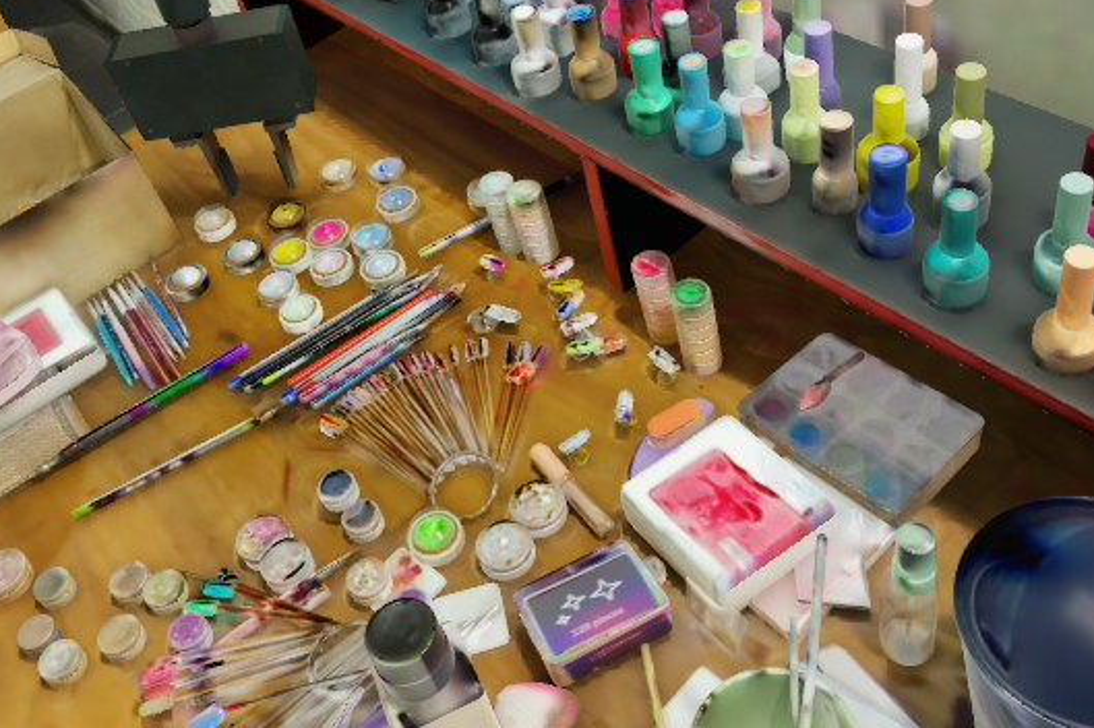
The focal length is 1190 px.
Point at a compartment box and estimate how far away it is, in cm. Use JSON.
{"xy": [896, 422], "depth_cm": 80.7}
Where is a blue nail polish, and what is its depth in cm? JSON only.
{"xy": [890, 160], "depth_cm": 69.3}
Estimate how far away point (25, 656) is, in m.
0.828
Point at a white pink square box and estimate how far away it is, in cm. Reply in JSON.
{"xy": [710, 513], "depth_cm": 76.2}
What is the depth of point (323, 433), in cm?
92.8
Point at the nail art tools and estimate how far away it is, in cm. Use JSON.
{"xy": [218, 671], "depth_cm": 77.5}
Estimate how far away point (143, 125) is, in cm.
101.6
